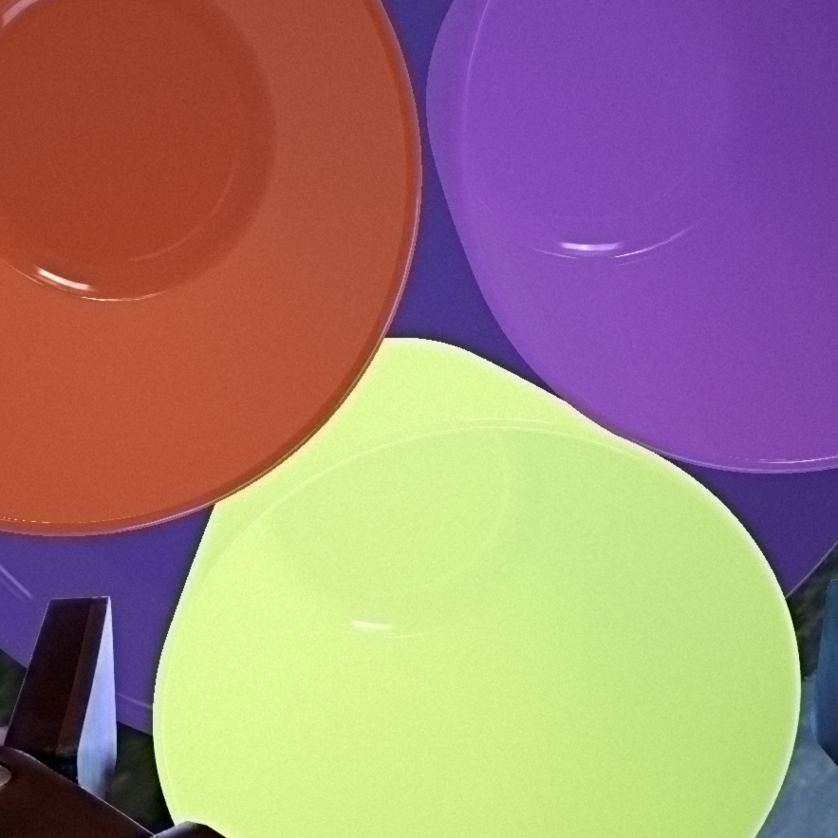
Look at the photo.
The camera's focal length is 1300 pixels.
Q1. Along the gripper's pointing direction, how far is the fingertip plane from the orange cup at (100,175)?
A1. Along the tool axis, the orange cup at (100,175) sits beyond the tool tip by 6.3 cm.

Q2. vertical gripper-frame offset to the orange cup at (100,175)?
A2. The TCP, moving up or down in the tool frame to center on the orange cup at (100,175), needs to go 5.1 cm up.

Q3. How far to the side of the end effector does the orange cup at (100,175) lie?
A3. The horizontal offset in the image from the tool tip to the orange cup at (100,175) is 4.8 cm left.

